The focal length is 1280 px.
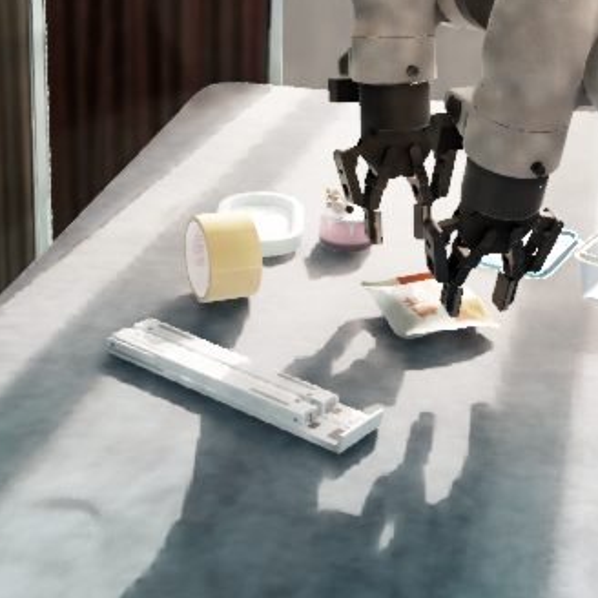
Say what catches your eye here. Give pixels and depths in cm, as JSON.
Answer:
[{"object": "white folded stand", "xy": [199, 363], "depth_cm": 117.1}, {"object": "yellow tape roll", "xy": [236, 243], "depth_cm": 129.3}]

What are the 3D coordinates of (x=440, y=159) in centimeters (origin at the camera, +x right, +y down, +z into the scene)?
(15.1, -14.9, 136.2)

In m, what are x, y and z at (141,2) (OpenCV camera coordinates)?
(-0.252, -0.474, 2.049)

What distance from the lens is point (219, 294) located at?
1.31 meters

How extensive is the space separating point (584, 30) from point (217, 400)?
44.9cm

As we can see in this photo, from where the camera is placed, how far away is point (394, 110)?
1301 mm

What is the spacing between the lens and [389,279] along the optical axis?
4.401 ft

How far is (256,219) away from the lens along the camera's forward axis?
1529mm

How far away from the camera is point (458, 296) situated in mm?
1184

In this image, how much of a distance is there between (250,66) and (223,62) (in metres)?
0.04

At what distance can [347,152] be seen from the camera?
131.7cm

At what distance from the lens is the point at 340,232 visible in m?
1.46

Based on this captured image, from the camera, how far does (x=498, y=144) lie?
1067 mm
